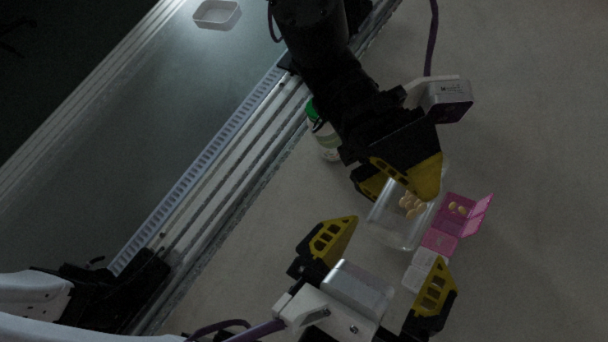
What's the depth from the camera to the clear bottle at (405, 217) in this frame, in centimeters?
27.5cm
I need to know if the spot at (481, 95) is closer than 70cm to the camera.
Yes
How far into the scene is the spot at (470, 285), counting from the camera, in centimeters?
39.3cm
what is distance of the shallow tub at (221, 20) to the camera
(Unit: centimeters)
82.4cm
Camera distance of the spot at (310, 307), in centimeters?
19.4cm
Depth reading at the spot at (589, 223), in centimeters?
39.4cm
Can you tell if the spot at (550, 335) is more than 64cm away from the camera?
No
